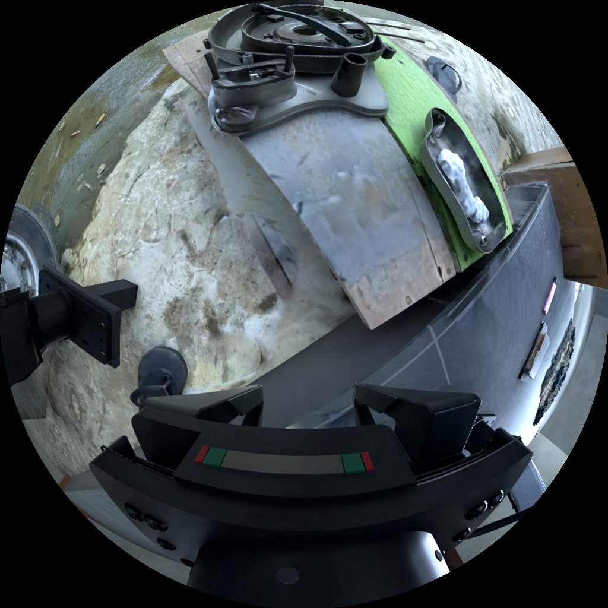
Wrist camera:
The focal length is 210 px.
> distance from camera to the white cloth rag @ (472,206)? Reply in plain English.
It's roughly 17.4cm from the lens.
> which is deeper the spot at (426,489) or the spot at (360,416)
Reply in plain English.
It's the spot at (360,416).
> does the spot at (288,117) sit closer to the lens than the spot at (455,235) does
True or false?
true
